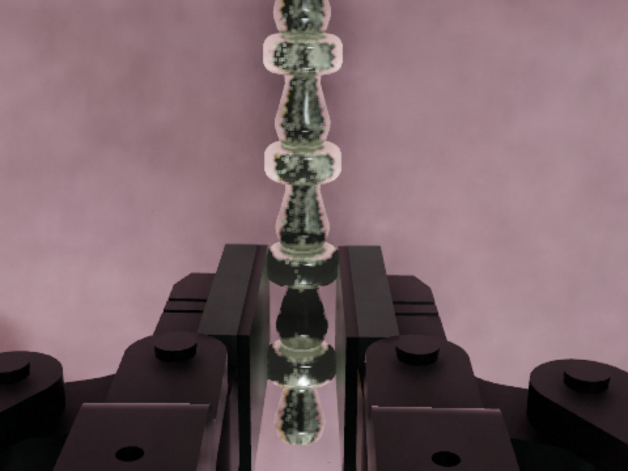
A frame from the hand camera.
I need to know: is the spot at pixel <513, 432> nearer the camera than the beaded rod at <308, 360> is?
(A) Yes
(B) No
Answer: (A) Yes
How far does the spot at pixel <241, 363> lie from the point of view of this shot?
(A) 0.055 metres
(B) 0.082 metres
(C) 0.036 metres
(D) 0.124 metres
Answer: (D) 0.124 metres
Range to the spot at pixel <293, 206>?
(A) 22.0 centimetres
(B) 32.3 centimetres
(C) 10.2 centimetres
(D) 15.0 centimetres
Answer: (D) 15.0 centimetres
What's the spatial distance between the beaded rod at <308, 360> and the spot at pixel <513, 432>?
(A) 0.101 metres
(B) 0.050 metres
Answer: (B) 0.050 metres
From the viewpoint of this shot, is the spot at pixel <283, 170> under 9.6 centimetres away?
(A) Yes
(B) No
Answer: (B) No
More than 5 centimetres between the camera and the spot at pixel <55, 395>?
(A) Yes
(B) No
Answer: (A) Yes
